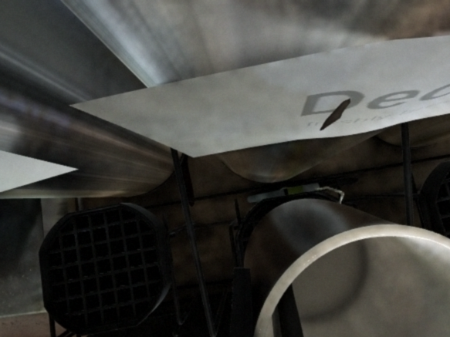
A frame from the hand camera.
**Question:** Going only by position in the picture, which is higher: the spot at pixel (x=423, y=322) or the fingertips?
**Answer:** the fingertips

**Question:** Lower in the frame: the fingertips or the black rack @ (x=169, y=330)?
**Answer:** the black rack @ (x=169, y=330)

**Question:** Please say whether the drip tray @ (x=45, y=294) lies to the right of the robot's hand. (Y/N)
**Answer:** N

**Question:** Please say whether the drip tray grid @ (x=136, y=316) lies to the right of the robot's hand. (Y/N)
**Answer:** N

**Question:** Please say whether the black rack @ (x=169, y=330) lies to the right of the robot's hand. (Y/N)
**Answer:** N

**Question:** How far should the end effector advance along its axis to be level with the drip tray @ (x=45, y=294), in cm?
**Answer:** 6.1 cm

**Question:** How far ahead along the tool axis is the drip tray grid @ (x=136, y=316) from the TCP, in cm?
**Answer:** 5.2 cm

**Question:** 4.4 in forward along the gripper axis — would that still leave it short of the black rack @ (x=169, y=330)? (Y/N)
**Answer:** N

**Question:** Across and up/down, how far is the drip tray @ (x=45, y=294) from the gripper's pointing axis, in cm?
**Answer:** left by 17.6 cm and down by 8.9 cm

